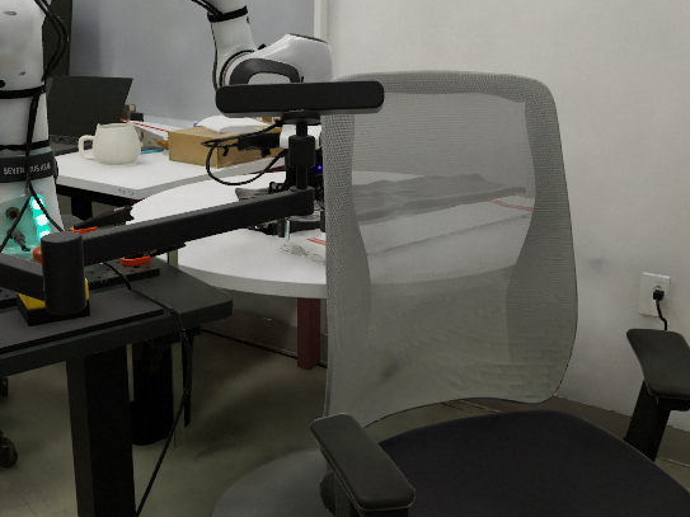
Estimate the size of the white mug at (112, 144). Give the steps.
Real size ≈ 16.4 cm
Edges: (79, 148), (139, 141)
Size in pixels = √((139 − 79)² + (148 − 141)²) = 60 px
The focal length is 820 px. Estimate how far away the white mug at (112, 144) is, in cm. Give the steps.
Distance from the camera = focal length × real size / size in pixels = 820 × 16.4 / 60 = 224.1 cm
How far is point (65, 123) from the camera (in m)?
2.535
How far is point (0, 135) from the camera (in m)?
1.164
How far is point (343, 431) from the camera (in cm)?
110.5
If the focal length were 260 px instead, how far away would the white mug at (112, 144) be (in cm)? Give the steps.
Distance from the camera = focal length × real size / size in pixels = 260 × 16.4 / 60 = 71.1 cm
